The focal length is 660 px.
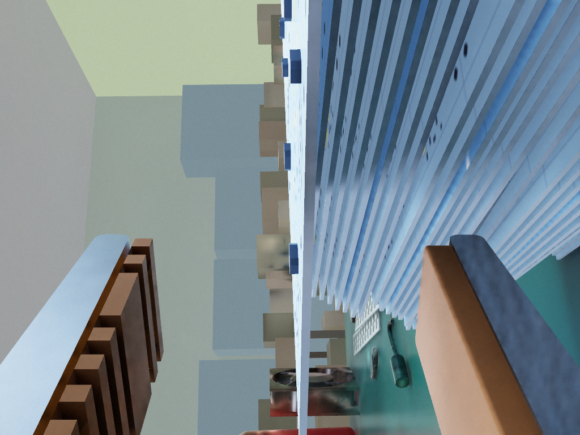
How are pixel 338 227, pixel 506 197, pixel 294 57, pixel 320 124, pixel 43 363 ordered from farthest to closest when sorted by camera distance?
pixel 338 227, pixel 506 197, pixel 320 124, pixel 294 57, pixel 43 363

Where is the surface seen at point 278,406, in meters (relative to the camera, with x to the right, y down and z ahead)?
(-0.015, 0.261, 0.913)

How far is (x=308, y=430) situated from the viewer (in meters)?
0.938

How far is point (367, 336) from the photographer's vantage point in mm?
784

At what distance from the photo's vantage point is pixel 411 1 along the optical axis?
97mm

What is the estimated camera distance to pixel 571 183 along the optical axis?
0.443ft

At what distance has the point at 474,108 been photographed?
0.370 feet

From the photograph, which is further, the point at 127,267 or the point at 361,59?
the point at 361,59

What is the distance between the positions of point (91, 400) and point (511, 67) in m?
0.076

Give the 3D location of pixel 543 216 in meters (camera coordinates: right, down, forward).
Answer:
(0.059, 0.000, 0.153)

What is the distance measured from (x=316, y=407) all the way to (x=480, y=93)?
827mm

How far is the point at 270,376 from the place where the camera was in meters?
0.952

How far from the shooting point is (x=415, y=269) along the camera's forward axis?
0.182 metres

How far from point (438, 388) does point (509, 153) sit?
66 mm

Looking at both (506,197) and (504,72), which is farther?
(506,197)

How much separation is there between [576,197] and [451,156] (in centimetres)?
3.4

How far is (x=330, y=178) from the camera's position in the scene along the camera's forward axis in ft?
0.483

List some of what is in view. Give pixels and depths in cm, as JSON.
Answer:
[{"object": "panel", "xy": [295, 69], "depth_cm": 7.6}]
